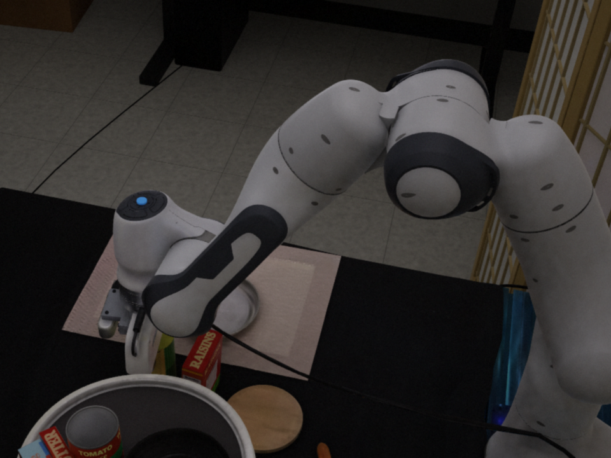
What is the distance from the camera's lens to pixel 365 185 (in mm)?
3119

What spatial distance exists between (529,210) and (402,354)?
0.588m

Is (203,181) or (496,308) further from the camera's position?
(203,181)

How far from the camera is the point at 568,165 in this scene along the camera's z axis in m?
0.978

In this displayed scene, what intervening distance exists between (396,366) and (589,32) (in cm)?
70.0

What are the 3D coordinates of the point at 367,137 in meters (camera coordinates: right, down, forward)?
(0.068, -0.102, 0.990)

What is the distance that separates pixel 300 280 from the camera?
1639 mm

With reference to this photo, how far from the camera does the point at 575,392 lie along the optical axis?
1068mm

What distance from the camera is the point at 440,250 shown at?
2893 mm

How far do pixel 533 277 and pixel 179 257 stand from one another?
0.447 meters

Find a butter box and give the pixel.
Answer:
(46,436)

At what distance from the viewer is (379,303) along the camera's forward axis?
1612 mm

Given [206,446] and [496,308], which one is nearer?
[206,446]

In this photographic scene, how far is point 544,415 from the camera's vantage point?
1215 millimetres

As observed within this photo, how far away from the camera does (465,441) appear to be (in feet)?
4.581

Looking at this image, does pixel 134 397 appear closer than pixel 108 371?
Yes

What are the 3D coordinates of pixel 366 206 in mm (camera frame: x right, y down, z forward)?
(205, -76, 3034)

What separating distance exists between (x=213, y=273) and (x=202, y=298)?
0.142 feet
